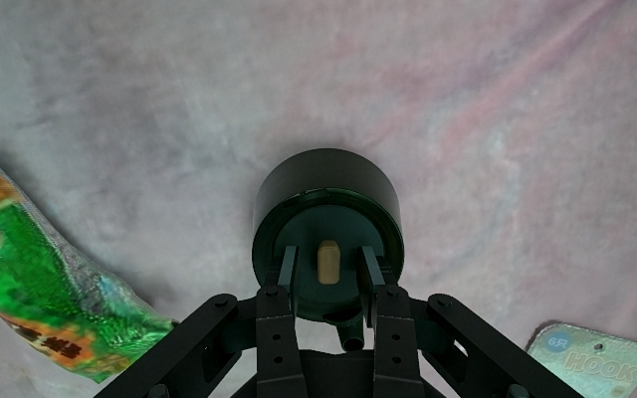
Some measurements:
Which horizontal and vertical shift centers the end effector on the black teapot at (360,177) in centimeters? -> 1.7 cm right, then 4.0 cm up
Should the TCP slide left or right to align with the point at (6,196)? -> Left
Am I, at my fingertips, closer than 14 cm to the point at (26,319)? -> No
